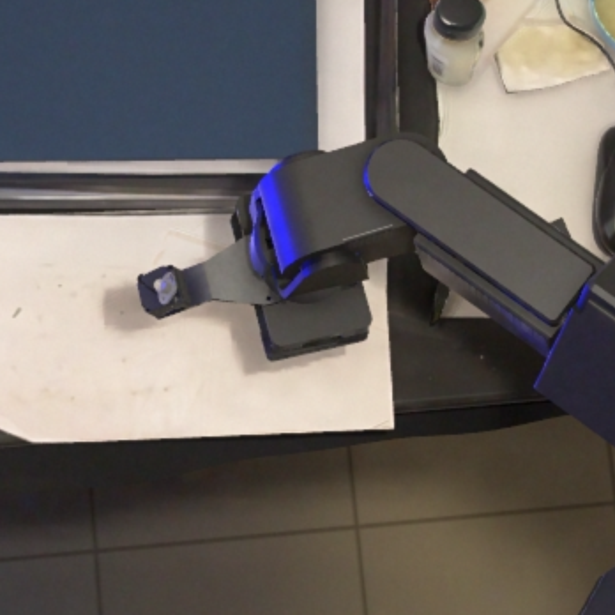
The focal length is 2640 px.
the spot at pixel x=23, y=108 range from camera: 1.80 m
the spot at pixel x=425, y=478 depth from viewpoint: 2.61 m
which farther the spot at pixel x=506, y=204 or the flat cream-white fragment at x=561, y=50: The flat cream-white fragment at x=561, y=50
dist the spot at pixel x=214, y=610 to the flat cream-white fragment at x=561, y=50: 0.89 m
